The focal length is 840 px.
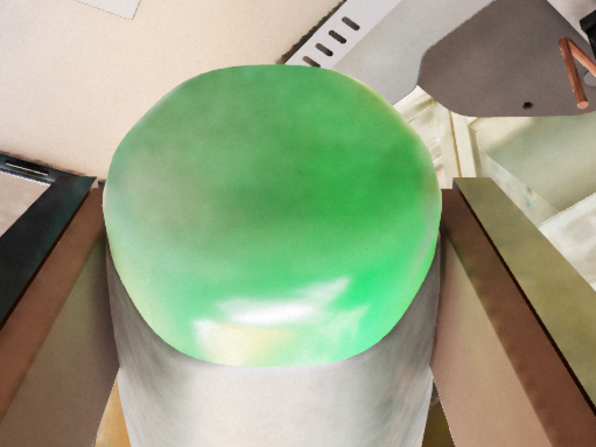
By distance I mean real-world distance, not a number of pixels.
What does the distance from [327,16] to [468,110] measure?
677 mm

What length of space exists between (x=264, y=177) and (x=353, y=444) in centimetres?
2.5

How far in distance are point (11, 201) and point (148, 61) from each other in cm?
11.9

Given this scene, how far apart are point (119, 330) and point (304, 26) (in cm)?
31.6

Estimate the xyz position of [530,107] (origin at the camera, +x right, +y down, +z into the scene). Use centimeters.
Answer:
(28.0, -13.9, 101.4)

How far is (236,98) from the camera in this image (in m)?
0.065

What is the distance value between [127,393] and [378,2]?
306 mm

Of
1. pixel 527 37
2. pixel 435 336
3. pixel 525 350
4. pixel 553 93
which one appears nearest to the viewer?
pixel 525 350

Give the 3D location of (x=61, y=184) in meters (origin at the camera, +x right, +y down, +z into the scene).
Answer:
(-0.022, -0.004, 0.080)

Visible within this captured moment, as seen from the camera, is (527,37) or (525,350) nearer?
(525,350)

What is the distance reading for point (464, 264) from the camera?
0.212ft

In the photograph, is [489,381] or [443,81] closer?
[489,381]

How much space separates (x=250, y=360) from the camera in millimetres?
61

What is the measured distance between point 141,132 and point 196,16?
0.317 metres

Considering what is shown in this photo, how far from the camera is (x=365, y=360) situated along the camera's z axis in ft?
0.207

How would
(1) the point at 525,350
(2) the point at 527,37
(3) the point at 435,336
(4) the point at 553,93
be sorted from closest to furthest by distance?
(1) the point at 525,350, (3) the point at 435,336, (2) the point at 527,37, (4) the point at 553,93

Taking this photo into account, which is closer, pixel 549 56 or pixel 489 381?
pixel 489 381

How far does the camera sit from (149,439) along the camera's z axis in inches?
3.05

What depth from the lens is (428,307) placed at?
0.071 meters

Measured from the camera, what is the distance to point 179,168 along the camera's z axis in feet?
0.198

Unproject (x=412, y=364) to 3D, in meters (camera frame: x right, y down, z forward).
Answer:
(0.010, 0.012, 0.072)

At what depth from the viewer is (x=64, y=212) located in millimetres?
73

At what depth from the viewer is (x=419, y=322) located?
0.070 meters
